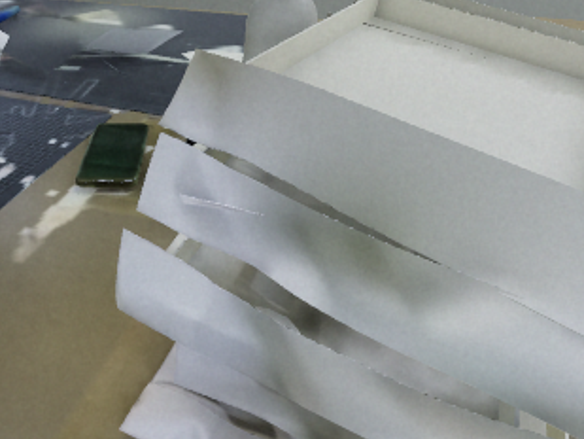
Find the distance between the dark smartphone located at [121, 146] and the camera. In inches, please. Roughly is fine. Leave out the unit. 28
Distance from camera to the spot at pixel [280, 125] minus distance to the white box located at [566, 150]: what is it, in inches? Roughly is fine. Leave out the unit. -3
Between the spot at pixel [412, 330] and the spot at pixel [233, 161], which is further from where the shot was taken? spot at pixel [233, 161]
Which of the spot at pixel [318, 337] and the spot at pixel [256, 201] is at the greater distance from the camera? spot at pixel [318, 337]
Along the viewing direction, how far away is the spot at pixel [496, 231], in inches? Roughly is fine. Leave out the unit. 11
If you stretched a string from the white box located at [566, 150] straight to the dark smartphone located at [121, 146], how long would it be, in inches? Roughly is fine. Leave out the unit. 20
